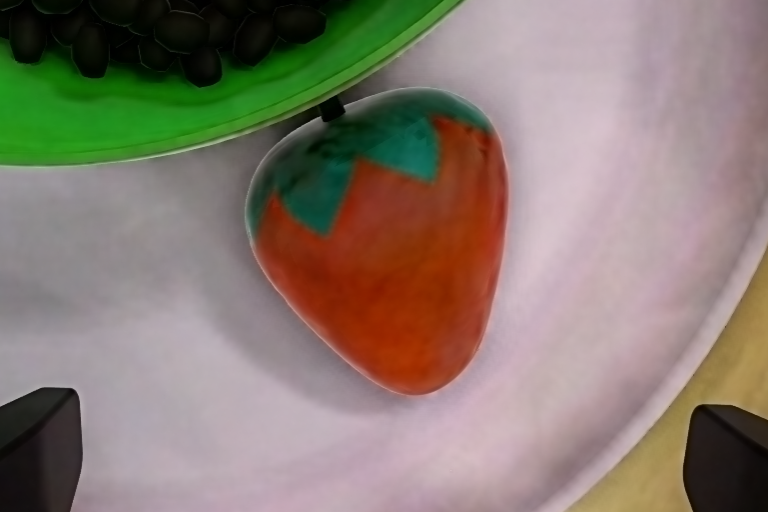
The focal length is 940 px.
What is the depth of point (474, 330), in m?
0.156
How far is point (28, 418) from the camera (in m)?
0.095
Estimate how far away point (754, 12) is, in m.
0.163
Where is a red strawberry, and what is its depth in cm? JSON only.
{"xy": [371, 208], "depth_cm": 13.6}
